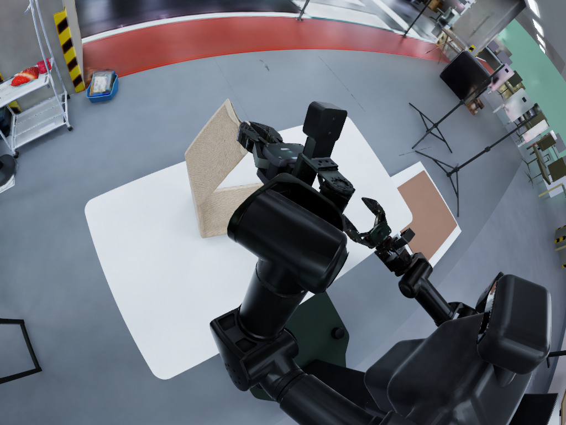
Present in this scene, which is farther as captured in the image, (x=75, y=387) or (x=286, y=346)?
(x=75, y=387)

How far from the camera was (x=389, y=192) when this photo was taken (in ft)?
3.62

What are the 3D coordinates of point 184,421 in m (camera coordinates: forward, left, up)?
(1.100, 0.569, -1.204)

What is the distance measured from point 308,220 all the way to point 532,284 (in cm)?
38.0

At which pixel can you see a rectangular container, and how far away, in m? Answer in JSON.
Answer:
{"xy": [109, 73], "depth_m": 1.610}

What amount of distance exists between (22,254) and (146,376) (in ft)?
3.69

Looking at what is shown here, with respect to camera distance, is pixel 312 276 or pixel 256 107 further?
pixel 256 107

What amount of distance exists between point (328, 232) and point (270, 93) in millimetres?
2210

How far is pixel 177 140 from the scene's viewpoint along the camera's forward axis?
5.681ft

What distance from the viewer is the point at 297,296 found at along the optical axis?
0.30 metres

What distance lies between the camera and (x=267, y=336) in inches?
14.48

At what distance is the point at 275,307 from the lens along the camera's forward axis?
31.2cm

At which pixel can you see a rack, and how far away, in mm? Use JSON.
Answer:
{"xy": [52, 120], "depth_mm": 1357}

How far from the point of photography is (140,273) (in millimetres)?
671

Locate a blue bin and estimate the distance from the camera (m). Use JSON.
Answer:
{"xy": [113, 91], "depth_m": 1.649}

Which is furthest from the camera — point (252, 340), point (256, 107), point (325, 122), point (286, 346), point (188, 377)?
point (256, 107)

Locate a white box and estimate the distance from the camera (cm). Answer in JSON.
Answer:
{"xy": [398, 181], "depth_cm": 216.2}

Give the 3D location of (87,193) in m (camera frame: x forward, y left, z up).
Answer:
(1.387, 1.283, 0.125)

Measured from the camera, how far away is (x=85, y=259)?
1253 mm

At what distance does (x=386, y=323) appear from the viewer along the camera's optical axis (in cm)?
173.3

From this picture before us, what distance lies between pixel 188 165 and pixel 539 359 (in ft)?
2.54
